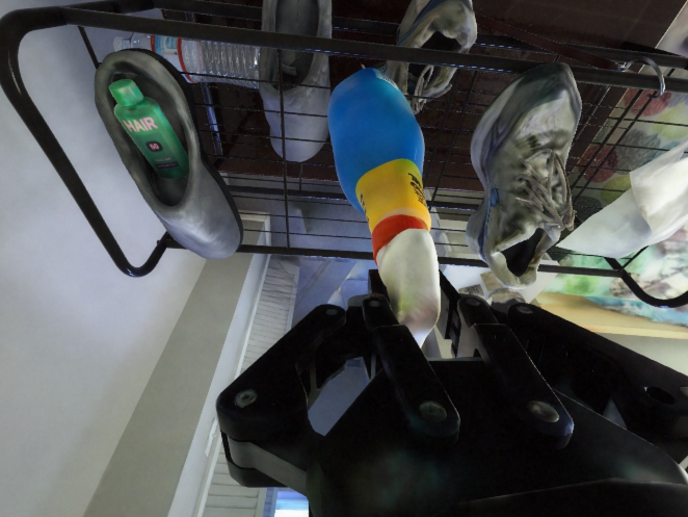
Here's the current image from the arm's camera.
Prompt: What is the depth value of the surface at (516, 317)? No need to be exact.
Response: Roughly 11 centimeters

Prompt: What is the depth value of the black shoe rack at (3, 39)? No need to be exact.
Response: Roughly 22 centimeters

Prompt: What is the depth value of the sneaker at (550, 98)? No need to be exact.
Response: Roughly 28 centimeters

